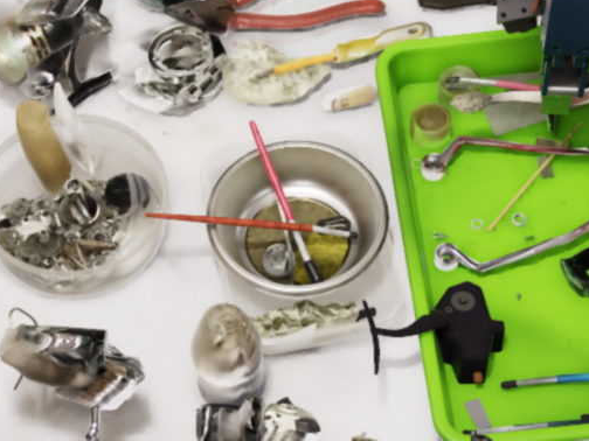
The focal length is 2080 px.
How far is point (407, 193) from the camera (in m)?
1.62
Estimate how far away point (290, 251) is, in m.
1.63
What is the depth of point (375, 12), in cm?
176.4
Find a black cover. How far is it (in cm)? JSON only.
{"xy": [588, 266], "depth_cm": 161.0}
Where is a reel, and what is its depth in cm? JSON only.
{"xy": [40, 56], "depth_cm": 166.7}
